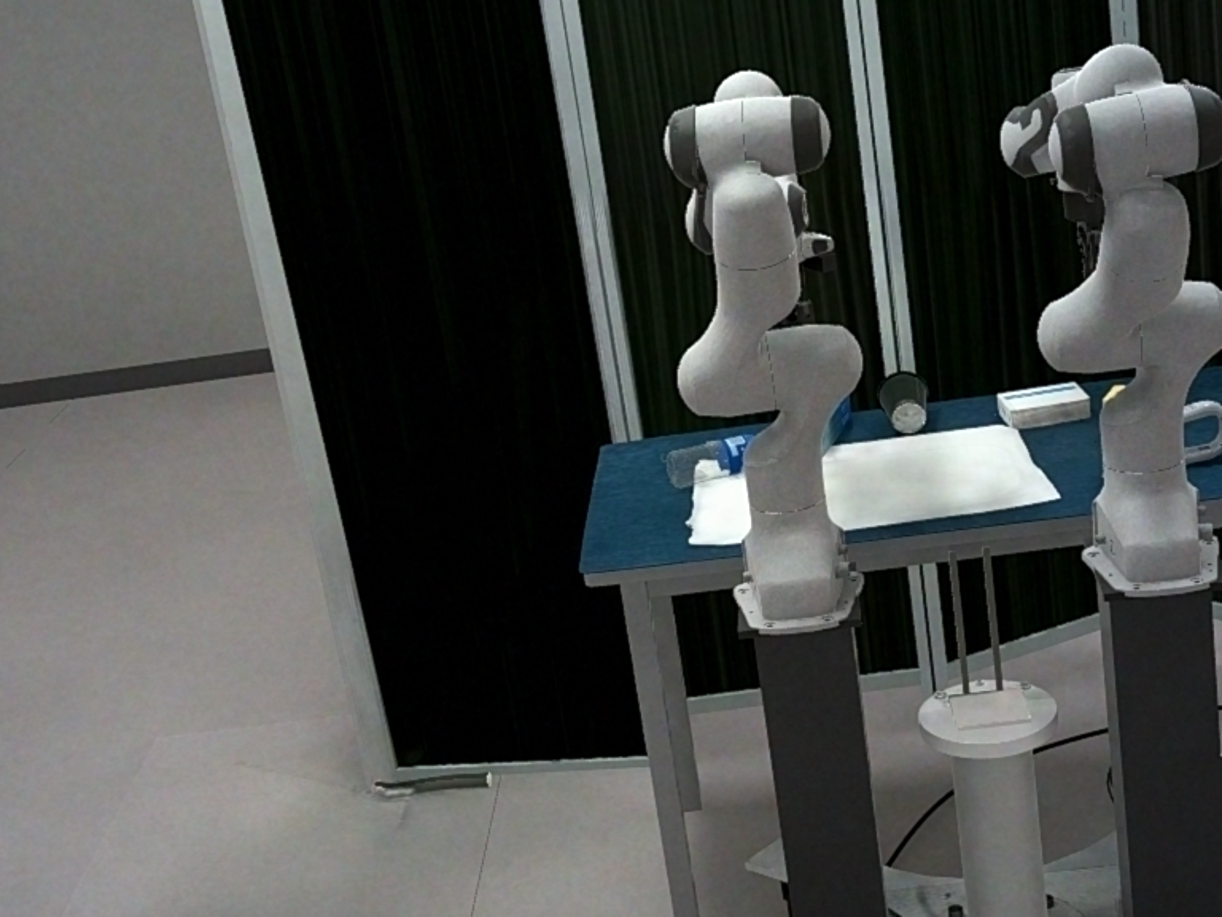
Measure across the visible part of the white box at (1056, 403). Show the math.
Real size ≈ 15.5 cm
Edges: (999, 413), (1089, 399)
Size in pixels = √((1089 − 999)² + (413 − 399)²) = 91 px
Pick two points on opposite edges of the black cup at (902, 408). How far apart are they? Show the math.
Real size ≈ 10.5 cm
Edges: (902, 374), (902, 432)
Size in pixels = 432 − 374 = 58 px
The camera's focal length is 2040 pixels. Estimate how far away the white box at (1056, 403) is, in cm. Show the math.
Distance = focal length × real size ÷ size in pixels = 2040 × 15.5 ÷ 91 = 347.5 cm
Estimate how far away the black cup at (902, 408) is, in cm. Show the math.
Distance = focal length × real size ÷ size in pixels = 2040 × 10.5 ÷ 58 = 369.3 cm
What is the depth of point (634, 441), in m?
3.707
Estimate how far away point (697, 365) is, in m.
2.813
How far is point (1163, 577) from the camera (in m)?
2.768
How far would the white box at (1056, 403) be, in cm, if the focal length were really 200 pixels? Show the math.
Distance = focal length × real size ÷ size in pixels = 200 × 15.5 ÷ 91 = 34.1 cm
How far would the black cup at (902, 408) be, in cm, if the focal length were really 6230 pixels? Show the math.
Distance = focal length × real size ÷ size in pixels = 6230 × 10.5 ÷ 58 = 1127.8 cm
